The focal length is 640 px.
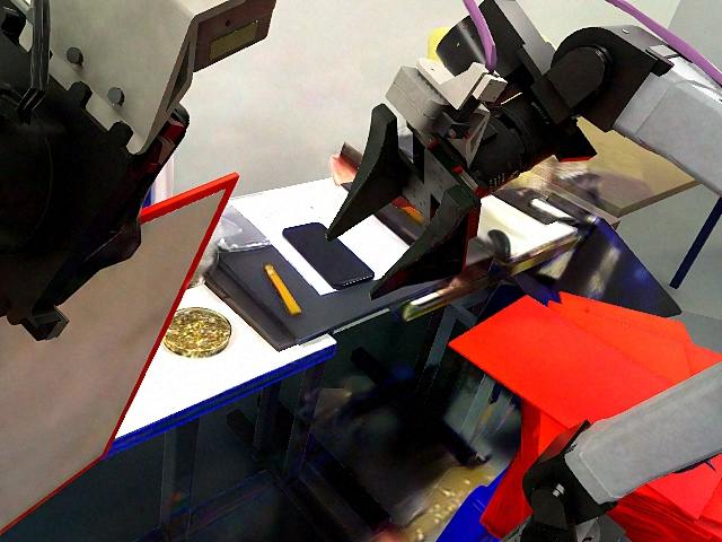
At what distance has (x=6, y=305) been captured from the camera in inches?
9.08

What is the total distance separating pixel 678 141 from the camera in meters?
0.430

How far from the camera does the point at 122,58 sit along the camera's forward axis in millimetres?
195

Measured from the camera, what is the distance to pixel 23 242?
0.672ft

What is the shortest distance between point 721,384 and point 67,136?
1.491ft

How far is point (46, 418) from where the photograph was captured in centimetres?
40.8

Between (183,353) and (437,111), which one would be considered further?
(183,353)

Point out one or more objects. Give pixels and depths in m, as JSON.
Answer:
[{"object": "black phone", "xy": [315, 242], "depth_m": 1.033}, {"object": "orange utility knife", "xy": [276, 280], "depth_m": 0.929}, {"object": "dark grey slab", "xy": [221, 280], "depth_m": 0.925}]

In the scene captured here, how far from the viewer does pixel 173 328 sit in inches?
32.08

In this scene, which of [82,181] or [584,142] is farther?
[584,142]

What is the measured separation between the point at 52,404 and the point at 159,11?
30.1cm

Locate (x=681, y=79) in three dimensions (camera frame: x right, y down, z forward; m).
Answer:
(0.210, -0.125, 0.416)

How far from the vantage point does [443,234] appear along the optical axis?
18.01 inches

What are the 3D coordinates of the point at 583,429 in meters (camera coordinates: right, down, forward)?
(0.208, 0.148, 0.594)

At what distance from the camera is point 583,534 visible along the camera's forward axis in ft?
1.929

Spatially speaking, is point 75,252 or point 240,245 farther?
point 240,245

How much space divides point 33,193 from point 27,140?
16mm

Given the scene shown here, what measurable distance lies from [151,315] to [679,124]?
0.374 m
